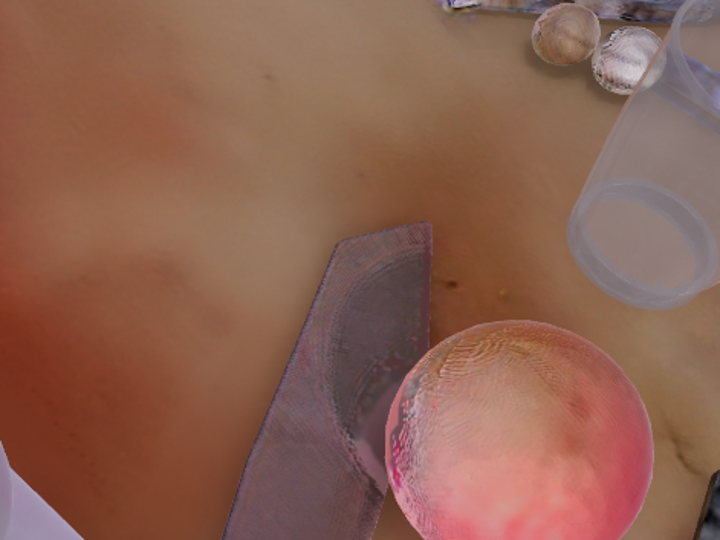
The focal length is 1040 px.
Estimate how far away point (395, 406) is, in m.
0.300
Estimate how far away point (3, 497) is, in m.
0.185
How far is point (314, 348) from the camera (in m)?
0.342
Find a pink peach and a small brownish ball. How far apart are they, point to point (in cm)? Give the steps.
Pink peach: at (549, 452), depth: about 26.7 cm
Small brownish ball: at (558, 43), depth: about 43.3 cm
Difference in the image plane: about 15.9 cm
Depth difference = 43.3 - 26.7 = 16.6 cm
Straight-line distance = sqrt(difference in the image plane^2 + depth difference^2) = sqrt(15.9^2 + 16.6^2) = 23.0 cm
